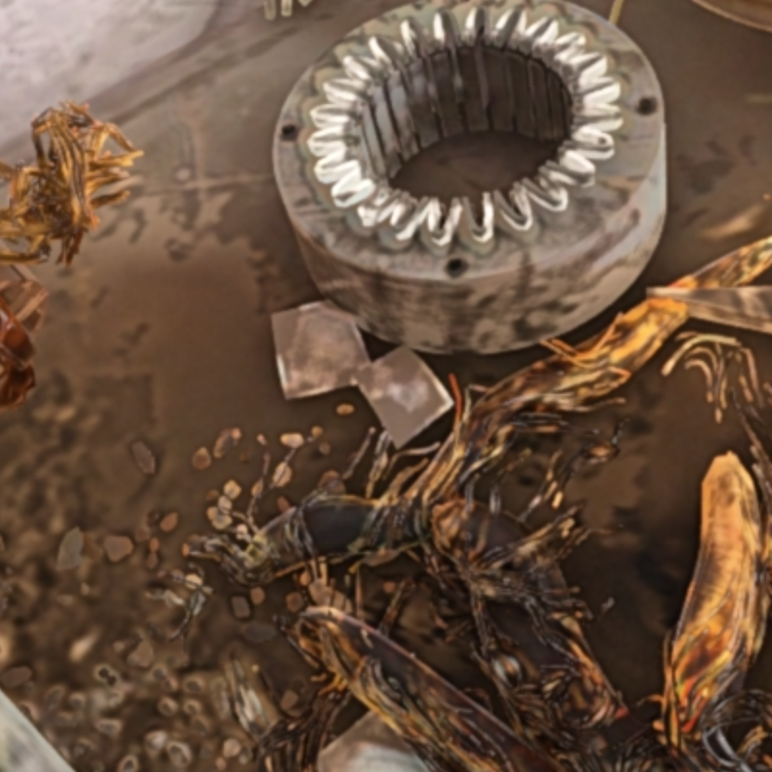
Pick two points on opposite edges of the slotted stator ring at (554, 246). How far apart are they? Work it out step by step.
Real span: about 9.1 cm
Edge pixels: (274, 172), (665, 172)
Span in the image = 665 - 274 = 391 px
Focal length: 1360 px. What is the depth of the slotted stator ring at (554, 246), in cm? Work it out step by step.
Distance from the camera = focal length * real span / span in the image = 1360 * 9.1 / 391 = 31.7 cm
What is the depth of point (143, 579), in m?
0.301
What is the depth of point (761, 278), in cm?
31.9
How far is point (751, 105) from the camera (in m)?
0.351
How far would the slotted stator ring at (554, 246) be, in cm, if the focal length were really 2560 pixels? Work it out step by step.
Distance from the camera = focal length * real span / span in the image = 2560 * 9.1 / 391 = 59.6 cm
